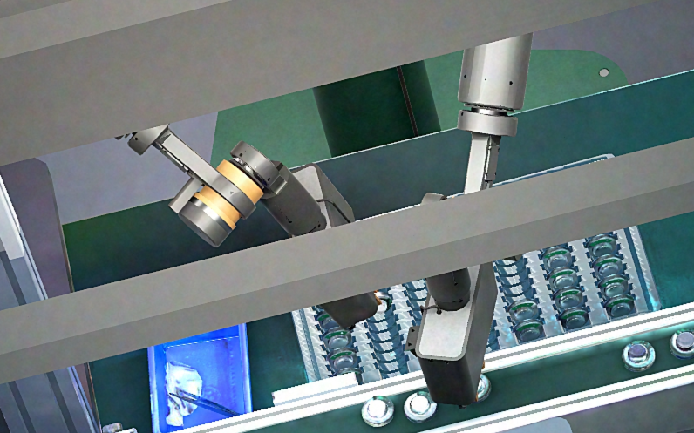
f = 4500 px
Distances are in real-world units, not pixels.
Operator: Can you measure the spot at pixel x=242, y=174 to the spot at pixel x=516, y=331?
Robot: roughly 0.38 metres
Operator: Please estimate how far the spot at pixel x=181, y=346 lies from the spot at pixel x=355, y=149.
Robot: roughly 0.53 metres
Operator: Give the depth of the spot at pixel x=516, y=331 relative to the camera.
Robot: roughly 4.54 metres
Operator: Judging from the image, how far is the spot at pixel x=426, y=200 from the spot at pixel x=282, y=177?
Robot: roughly 0.24 metres
Operator: quick q: the spot at pixel x=242, y=174 farther from cam than the spot at pixel x=355, y=149? Write 1 for yes and 0 for no.
Robot: 0
Operator: What depth does the camera see the spot at pixel x=181, y=346 at?
Robot: roughly 4.63 metres
Operator: Estimate the distance between the camera and the spot at pixel x=426, y=200.
Robot: roughly 4.17 metres
Operator: What's the z-distance of the spot at pixel x=202, y=355 from the camera?
Robot: roughly 4.62 metres
